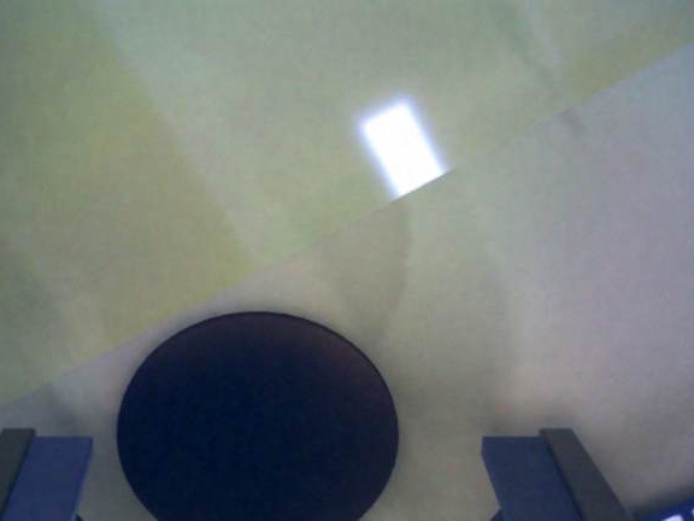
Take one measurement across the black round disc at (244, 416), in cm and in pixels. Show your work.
Physical span ≈ 4.1 cm
Edges: (118, 416), (396, 416)
Span in pixels = 396 − 118 = 278 px
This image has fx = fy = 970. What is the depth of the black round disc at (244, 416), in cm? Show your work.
Distance = focal length × physical span / span in pixels = 970 × 4.1 / 278 = 14.3 cm
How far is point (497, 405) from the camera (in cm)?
14.4
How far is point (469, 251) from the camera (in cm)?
13.5
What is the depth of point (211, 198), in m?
0.13
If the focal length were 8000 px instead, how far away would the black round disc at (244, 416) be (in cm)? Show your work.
Distance = focal length × physical span / span in pixels = 8000 × 4.1 / 278 = 118.0 cm
